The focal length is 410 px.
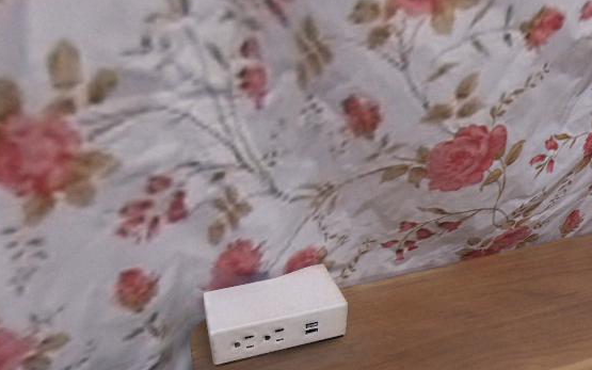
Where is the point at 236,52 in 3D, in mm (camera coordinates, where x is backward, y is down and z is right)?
(-305, -98, -44)

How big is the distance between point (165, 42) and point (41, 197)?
144 mm

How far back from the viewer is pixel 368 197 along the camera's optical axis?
1.423 ft

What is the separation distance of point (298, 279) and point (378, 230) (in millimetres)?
110

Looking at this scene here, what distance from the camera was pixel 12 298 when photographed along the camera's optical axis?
31.7 cm

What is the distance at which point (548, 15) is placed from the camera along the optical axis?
1.195 feet

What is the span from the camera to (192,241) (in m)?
0.371

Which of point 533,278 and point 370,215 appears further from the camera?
point 533,278

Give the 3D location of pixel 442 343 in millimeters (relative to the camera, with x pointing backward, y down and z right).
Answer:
(-432, 165, 152)

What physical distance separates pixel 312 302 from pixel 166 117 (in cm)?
23.0

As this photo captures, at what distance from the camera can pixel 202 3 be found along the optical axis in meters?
0.281

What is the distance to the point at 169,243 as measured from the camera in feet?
1.184

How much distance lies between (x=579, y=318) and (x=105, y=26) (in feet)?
1.787

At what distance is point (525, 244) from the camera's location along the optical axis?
0.581 m

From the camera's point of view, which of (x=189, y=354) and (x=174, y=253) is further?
(x=189, y=354)

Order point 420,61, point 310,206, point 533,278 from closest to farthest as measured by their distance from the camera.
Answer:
point 420,61
point 310,206
point 533,278

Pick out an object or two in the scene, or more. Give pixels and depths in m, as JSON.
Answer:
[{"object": "white power socket box", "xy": [304, 314], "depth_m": 0.404}]

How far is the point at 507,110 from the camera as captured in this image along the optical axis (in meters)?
0.399
